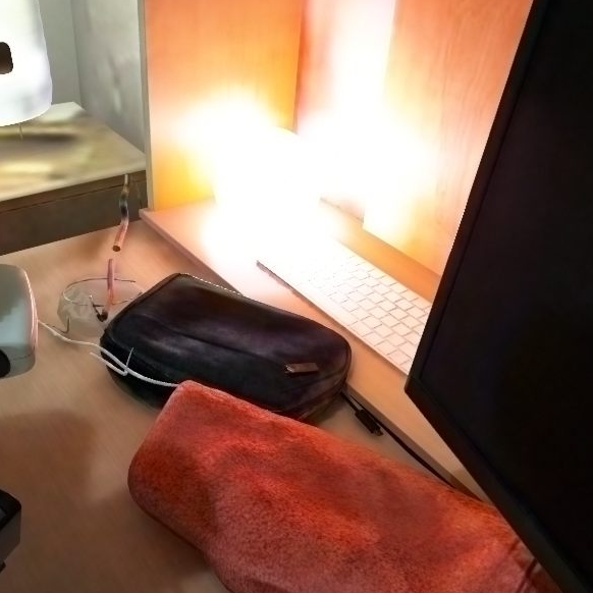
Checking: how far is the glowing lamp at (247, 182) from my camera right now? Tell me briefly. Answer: Depth: 0.865 m.
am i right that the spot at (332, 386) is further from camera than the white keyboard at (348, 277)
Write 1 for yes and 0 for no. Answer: 0
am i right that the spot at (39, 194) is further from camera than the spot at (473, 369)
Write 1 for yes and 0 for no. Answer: 1
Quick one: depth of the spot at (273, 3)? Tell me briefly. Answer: Approximately 0.934 m.
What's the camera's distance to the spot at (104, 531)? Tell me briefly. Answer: About 0.560 m.
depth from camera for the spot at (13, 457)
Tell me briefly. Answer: Estimated at 0.616 m.
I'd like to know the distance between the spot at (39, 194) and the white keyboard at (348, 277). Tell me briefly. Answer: Somewhere around 0.588 m.
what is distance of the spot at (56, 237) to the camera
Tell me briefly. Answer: Roughly 1.207 m.
